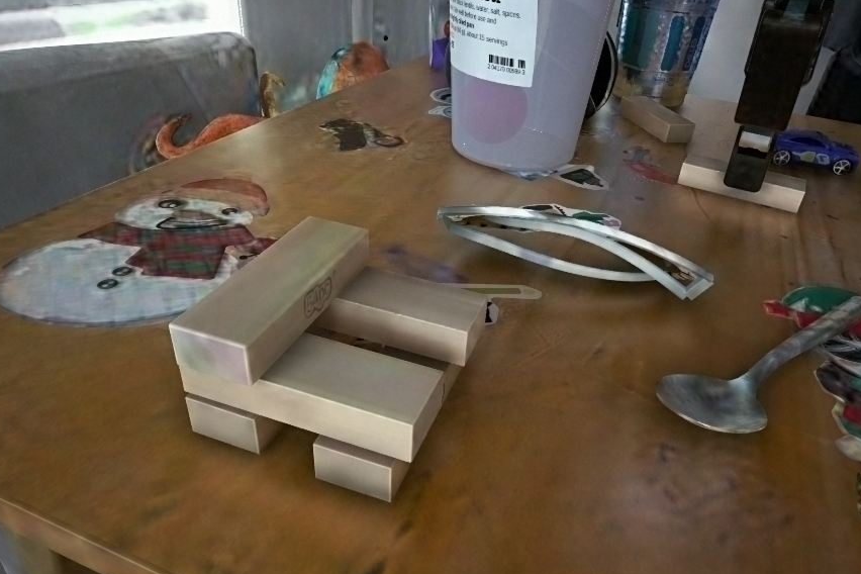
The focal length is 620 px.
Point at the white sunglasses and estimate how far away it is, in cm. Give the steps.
Location: (653, 261)
Opposite edges: (437, 211), (713, 280)
Size in the image = sqrt((713 - 437)**2 + (280 - 211)**2) = 284 px
True size ~ 12.4 cm
Depth = focal length * true size / size in the image = 620 * 12.4 / 284 = 27.1 cm
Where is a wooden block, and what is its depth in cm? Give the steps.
Location: (369, 394)
Opposite edges: (297, 427), (325, 338)
Size in the image = sqrt((325 - 297)**2 + (427 - 338)**2) = 93 px
True size ~ 2.8 cm
Depth = focal length * true size / size in the image = 620 * 2.8 / 93 = 18.7 cm
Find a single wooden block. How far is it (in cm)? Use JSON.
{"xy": [681, 131], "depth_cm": 47.9}
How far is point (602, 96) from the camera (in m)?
0.500
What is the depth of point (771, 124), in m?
0.328
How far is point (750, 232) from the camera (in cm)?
35.7
